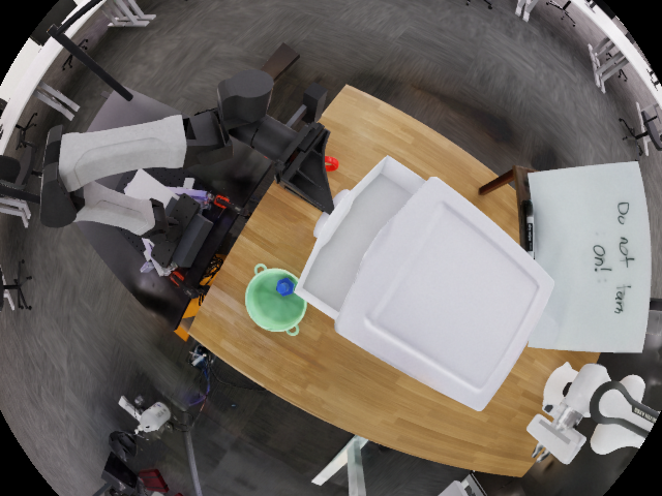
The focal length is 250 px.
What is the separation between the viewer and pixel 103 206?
293mm

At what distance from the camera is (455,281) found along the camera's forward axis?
1.115 feet

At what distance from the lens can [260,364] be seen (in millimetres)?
633

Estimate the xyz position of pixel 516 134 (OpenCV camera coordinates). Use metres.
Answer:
(1.387, -0.846, 1.408)

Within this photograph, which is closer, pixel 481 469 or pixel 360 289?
pixel 360 289

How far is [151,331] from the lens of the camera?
1350 millimetres

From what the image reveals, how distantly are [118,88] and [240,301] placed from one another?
0.975 meters

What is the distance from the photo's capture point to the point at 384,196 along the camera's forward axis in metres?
0.432

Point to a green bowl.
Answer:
(287, 309)

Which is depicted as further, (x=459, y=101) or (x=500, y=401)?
(x=459, y=101)

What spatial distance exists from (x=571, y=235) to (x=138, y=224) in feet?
2.976

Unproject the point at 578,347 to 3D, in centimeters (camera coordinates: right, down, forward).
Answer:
(53.8, 21.7, 33.1)

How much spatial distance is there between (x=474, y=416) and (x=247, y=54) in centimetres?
249.4

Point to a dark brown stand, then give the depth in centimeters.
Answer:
[523,191], 46.4 centimeters

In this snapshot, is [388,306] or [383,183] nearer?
[388,306]

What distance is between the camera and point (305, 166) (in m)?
0.348

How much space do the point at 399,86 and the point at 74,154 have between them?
5.849 ft

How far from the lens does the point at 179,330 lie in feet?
4.424

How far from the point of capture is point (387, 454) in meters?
1.265
